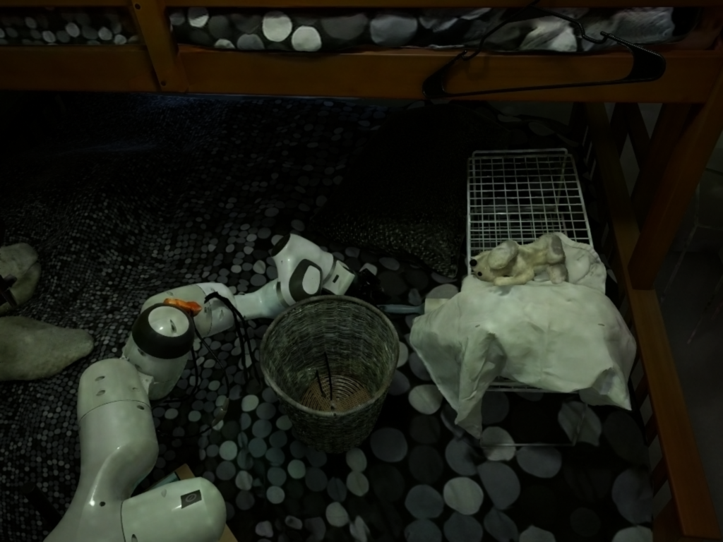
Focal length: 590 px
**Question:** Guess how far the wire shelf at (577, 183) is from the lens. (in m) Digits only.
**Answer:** 1.34

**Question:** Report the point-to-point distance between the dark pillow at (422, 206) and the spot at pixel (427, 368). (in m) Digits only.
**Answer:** 0.58

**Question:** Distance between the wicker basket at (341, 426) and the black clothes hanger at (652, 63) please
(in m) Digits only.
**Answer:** 0.81

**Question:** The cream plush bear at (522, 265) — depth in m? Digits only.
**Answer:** 1.13

